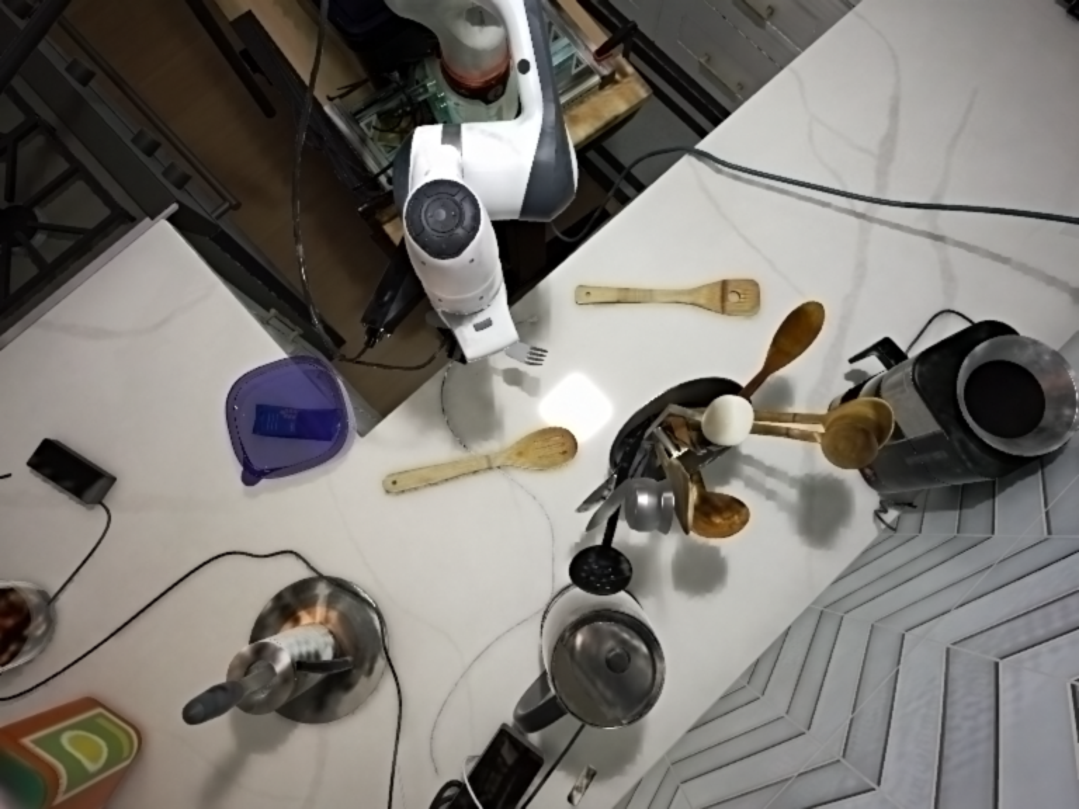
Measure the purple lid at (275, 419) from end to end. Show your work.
True span ≈ 17.2 cm
Endpoints: (229, 432), (344, 401)
Span in the image = √((344 - 229)² + (432 - 401)²) = 119 px
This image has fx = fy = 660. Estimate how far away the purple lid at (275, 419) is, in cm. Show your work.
Distance from the camera = focal length · true span / span in the image = 660 · 17.2 / 119 = 95.4 cm
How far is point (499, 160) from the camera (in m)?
0.634
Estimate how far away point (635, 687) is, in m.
0.719
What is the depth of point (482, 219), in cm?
59.2
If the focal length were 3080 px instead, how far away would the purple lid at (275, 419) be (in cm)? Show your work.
Distance from the camera = focal length · true span / span in the image = 3080 · 17.2 / 119 = 445.2 cm
